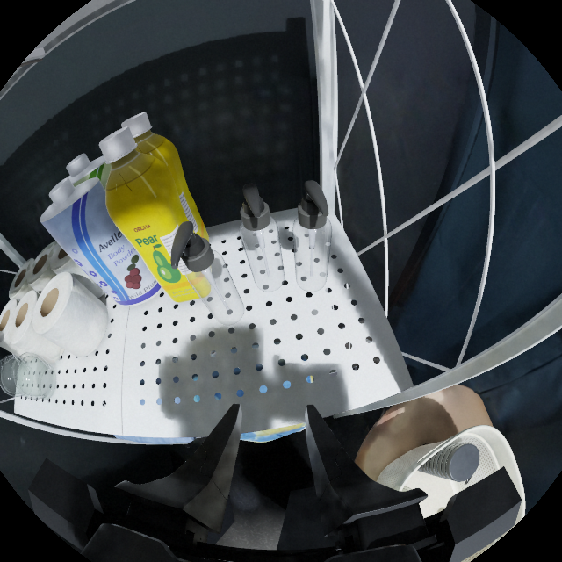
Could you check which is nearer to the camera, point x=140, y=179 or the clear round container at x=37, y=380?
point x=140, y=179
please estimate depth for the pump bottle at x=307, y=239
Report lengths in mm.
213
Camera-to-paper roll at x=63, y=312 range? Report lengths in mm.
203
Determine whether point x=98, y=226 is located at a distance greater than 400 millimeters from the camera. True or false?
False.
What is the distance between the camera and point x=109, y=256? Report lengths in mm.
219
